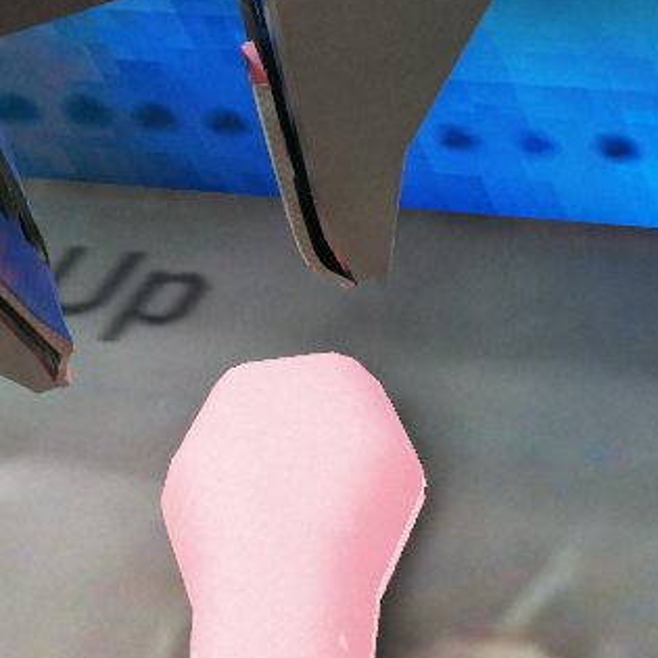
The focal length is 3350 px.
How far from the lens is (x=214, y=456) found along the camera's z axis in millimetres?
362

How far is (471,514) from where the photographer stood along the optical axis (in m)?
0.36

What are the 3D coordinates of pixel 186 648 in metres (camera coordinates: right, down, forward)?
(-0.015, 0.034, 0.357)

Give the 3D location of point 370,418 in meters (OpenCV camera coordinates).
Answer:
(0.005, 0.010, 0.364)

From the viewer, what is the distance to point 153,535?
372 mm

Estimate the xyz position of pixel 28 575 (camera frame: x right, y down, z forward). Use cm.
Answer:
(-3.3, 2.7, 37.1)

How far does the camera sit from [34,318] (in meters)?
0.29

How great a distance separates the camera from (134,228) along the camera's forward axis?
418 mm

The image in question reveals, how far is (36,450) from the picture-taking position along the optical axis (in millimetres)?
388

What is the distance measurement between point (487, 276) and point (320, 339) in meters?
0.02

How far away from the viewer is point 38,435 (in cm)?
39.0

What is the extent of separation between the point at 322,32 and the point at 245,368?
13.0 cm

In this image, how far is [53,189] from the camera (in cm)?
42.8

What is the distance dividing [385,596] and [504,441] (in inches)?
1.02

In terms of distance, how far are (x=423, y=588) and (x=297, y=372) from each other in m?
0.03

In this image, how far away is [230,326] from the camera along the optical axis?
1.307 ft
